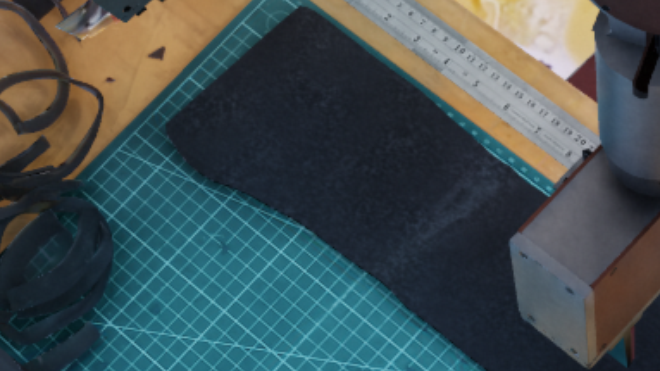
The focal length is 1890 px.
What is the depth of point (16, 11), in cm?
123.7
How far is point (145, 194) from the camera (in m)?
1.188
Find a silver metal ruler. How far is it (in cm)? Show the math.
Pixel: (491, 94)
Edges: (451, 81), (477, 46)
Size in pixels = √((477 − 451)² + (81 − 46)²) = 44 px
Actual size ≈ 2.9 cm
Distance from the camera = focal length × actual size ÷ size in pixels = 1890 × 2.9 ÷ 44 = 124.6 cm
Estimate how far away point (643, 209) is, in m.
0.825
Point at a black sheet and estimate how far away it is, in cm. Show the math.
Pixel: (300, 145)
Edges: (436, 330), (540, 190)
Size in pixels = √((540 − 436)² + (330 − 190)²) = 174 px
Actual size ≈ 10.8 cm
Distance from the camera = focal length × actual size ÷ size in pixels = 1890 × 10.8 ÷ 174 = 117.3 cm
